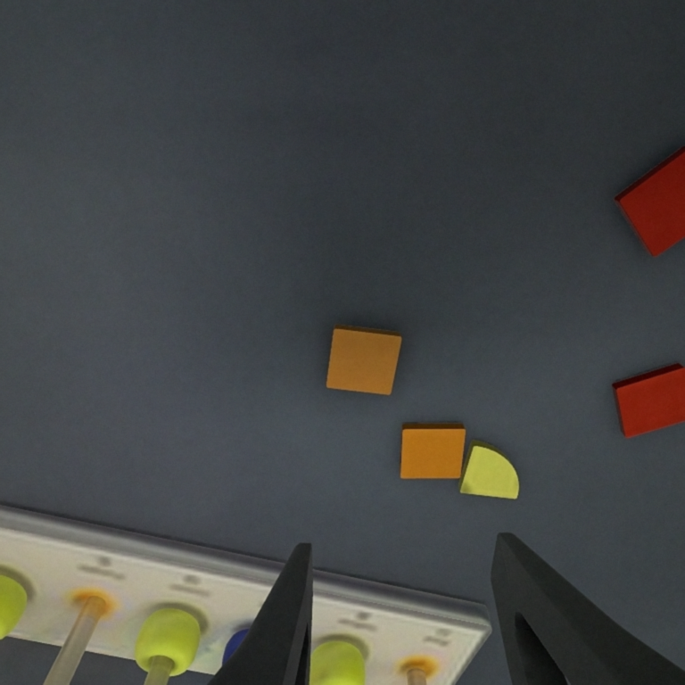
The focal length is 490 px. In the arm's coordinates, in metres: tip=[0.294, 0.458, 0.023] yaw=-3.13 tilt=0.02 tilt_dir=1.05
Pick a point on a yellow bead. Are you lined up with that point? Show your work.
Yellow bead: at (158, 631)
Where the gripper would land: (380, 375)
Error right in the picture ≈ -0.094 m
Error up in the picture ≈ -0.116 m
Picture right, in the arm's axes = (cos(yaw), sin(yaw)) = (cos(-3.13), sin(-3.13)) = (-1.000, -0.012)
Picture up, in the arm's axes = (-sin(yaw), cos(yaw)) = (0.012, -1.000)
Move = error right · picture right + error up · picture up = -0.094 · (-1.000, -0.012) + (-0.116) · (0.012, -1.000) = (0.093, 0.117) m
Goal = tip + move = (0.294, 0.458) + (0.093, 0.117) = (0.387, 0.575) m
Length of the move = √(0.093² + 0.117²) = 0.149 m
Lined up (within 0.02 m)? 0.149 ≥ 0.02, so no
